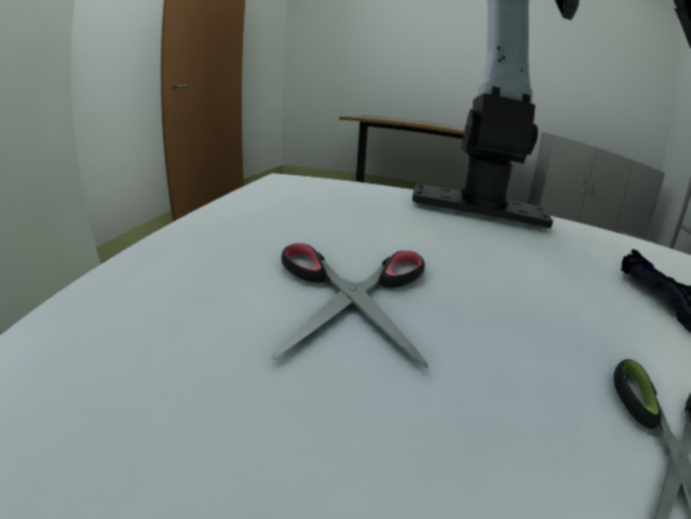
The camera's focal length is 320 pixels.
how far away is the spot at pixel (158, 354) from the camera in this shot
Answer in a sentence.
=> Along the camera's viewing axis, the spot at pixel (158, 354) is 0.157 m out.
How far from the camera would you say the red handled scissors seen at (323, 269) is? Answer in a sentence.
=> The red handled scissors seen at (323, 269) is at a depth of 0.233 m.
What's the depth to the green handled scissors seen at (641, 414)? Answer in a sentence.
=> The camera is separated from the green handled scissors seen at (641, 414) by 0.109 m.
